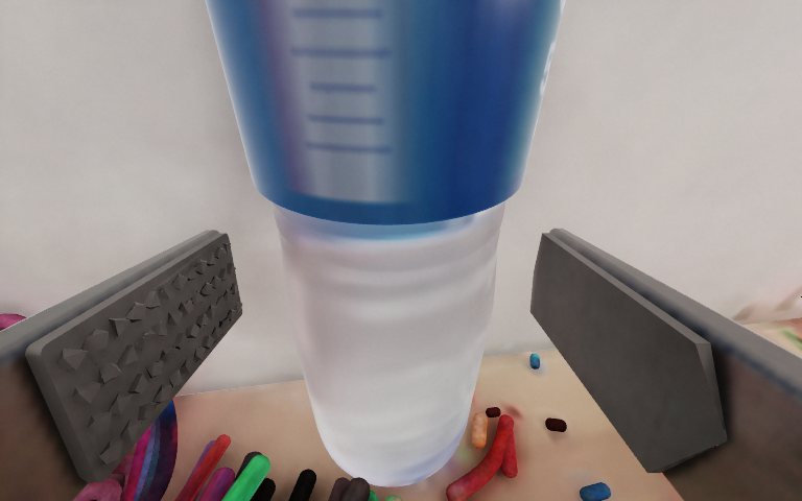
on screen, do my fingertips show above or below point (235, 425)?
above

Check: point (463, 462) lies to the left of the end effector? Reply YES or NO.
NO

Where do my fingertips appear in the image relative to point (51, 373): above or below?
above

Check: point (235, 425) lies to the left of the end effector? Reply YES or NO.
YES

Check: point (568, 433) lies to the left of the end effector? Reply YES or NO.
NO

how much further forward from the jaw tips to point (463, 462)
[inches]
~0.3 inches

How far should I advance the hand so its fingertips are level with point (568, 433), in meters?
~0.018 meters

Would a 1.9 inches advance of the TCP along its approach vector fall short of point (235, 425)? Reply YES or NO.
NO

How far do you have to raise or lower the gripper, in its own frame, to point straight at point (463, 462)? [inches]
3.3 inches down

